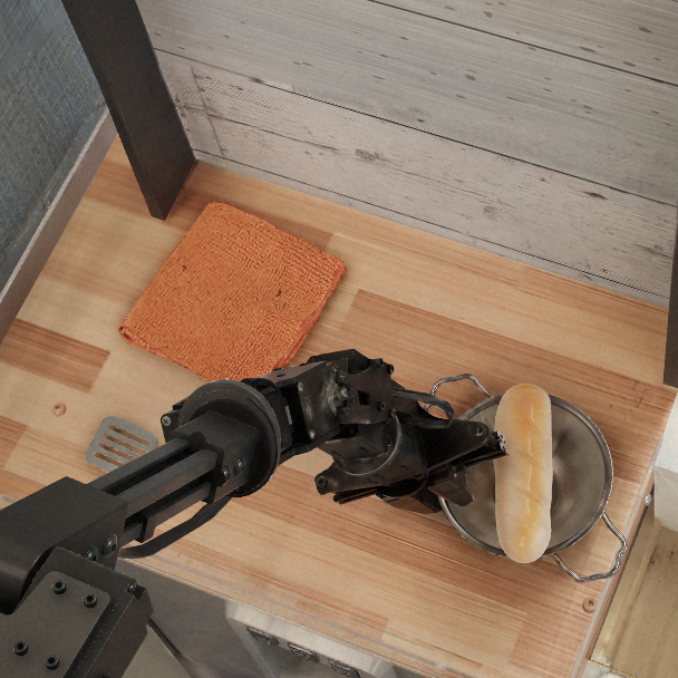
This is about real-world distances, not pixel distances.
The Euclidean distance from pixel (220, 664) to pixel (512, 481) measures 49 cm.
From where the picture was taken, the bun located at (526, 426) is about 94 cm away.
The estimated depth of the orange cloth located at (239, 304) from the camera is 104 cm.
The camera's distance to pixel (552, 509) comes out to 97 cm.
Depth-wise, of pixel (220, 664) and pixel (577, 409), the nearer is pixel (577, 409).
